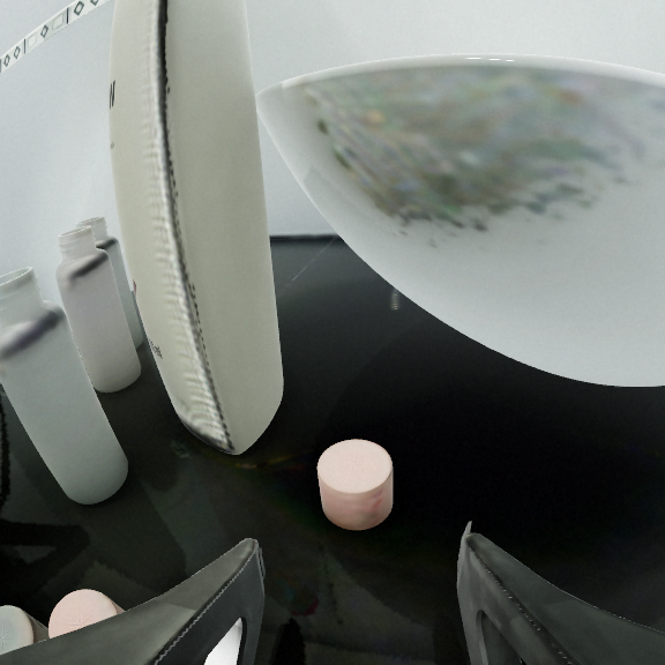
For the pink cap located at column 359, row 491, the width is two centimetres.
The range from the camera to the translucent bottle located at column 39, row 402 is nine centimetres.
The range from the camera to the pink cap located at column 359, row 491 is ten centimetres.
